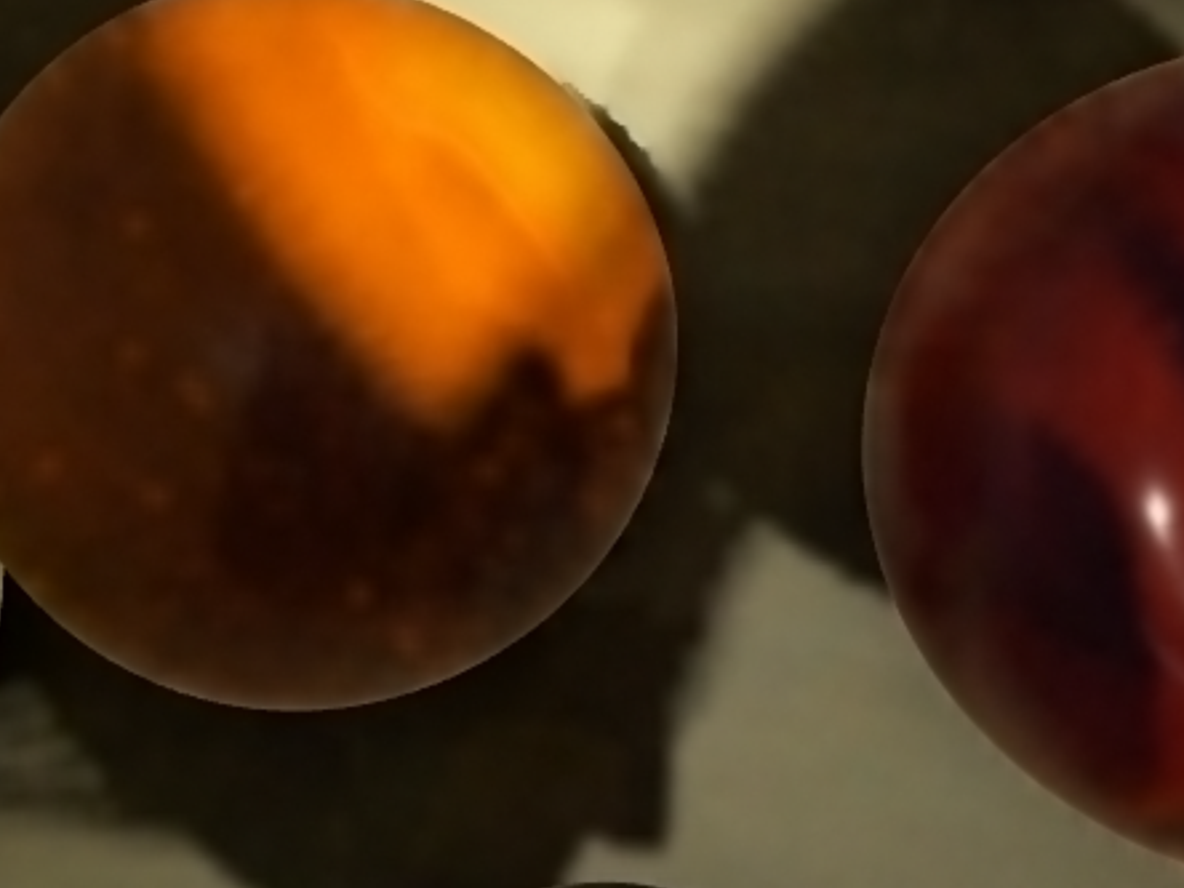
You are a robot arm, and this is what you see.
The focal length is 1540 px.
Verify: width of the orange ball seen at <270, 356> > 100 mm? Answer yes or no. No
